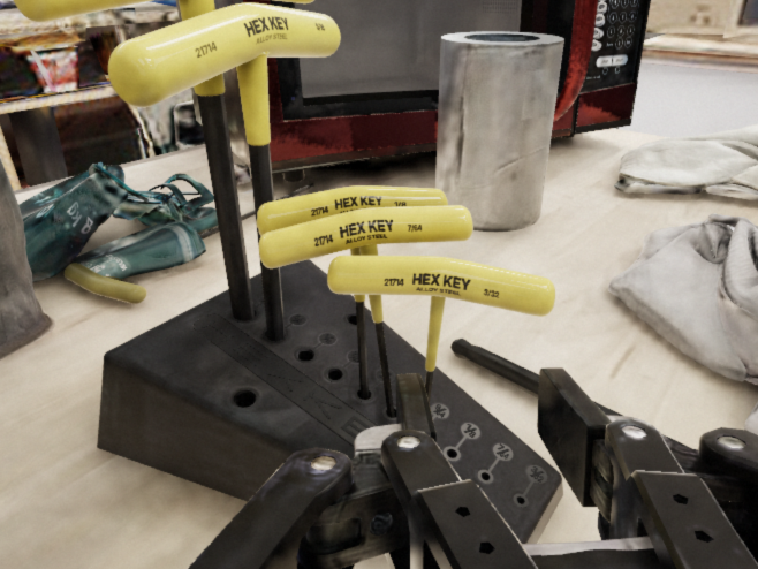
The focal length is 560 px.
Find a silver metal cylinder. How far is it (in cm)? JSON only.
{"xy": [494, 139], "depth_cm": 45.3}
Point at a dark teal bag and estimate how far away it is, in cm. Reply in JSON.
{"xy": [173, 244], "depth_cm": 42.9}
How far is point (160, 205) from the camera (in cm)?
43.9
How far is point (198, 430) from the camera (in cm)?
24.4
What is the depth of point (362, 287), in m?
0.20
